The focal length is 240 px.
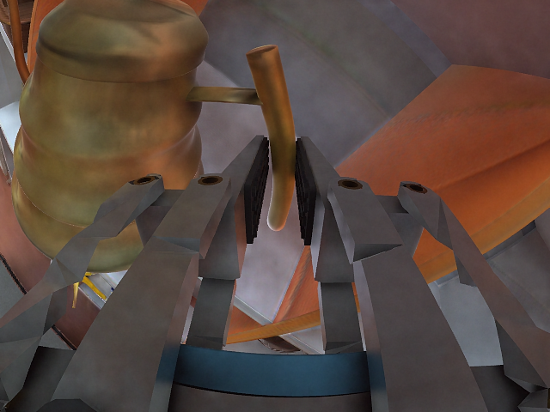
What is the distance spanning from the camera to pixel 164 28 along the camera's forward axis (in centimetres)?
6.0

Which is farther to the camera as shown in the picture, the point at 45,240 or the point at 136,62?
the point at 45,240

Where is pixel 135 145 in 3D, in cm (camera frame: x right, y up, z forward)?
(-5.3, 2.3, 7.9)

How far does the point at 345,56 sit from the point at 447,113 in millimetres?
201

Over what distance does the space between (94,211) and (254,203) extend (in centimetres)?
7.6

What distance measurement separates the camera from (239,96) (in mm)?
93

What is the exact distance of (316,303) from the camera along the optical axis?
0.526 feet

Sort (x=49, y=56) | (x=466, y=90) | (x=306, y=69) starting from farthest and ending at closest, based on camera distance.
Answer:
(x=306, y=69)
(x=466, y=90)
(x=49, y=56)

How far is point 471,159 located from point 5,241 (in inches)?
53.90

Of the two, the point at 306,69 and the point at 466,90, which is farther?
the point at 306,69

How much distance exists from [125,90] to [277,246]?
0.20 meters

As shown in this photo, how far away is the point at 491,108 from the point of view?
0.388ft

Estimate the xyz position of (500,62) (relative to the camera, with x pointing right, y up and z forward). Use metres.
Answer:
(0.199, 0.127, 0.116)

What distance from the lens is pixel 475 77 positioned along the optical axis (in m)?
0.16

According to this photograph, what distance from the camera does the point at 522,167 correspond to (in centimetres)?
7.3

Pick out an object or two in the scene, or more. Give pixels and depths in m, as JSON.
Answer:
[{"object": "brass kettle", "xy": [143, 131], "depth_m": 0.080}]

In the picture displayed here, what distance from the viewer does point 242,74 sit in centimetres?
38.3

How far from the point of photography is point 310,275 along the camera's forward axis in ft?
0.66
